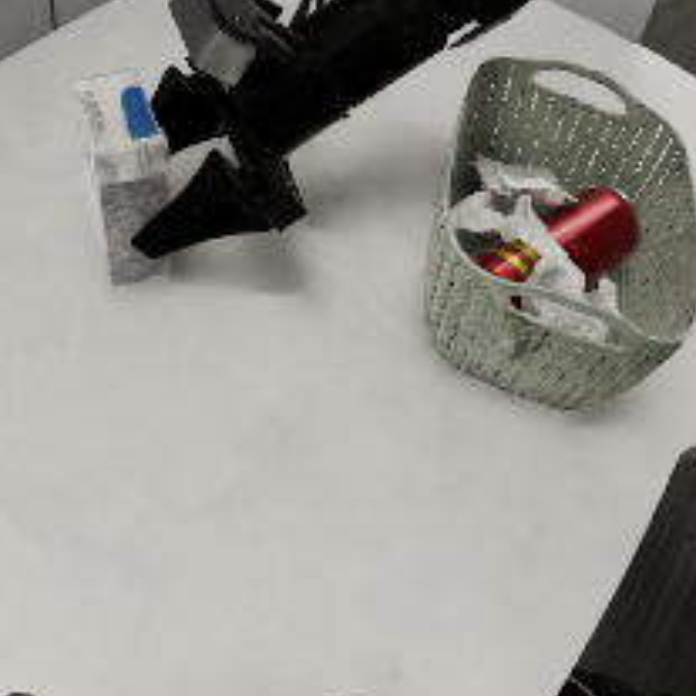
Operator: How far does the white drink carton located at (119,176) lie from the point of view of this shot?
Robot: 35.8 cm
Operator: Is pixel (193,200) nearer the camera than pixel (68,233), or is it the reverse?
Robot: pixel (193,200)
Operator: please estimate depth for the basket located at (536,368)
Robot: 39.9 cm
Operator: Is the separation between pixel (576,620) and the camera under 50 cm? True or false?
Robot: true
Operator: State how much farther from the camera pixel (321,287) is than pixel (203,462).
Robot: 7.9 cm
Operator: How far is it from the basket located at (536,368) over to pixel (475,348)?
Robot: 3.4 cm
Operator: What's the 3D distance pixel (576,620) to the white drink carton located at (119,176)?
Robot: 32.4 cm
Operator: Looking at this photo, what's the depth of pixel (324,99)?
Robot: 38.1 cm
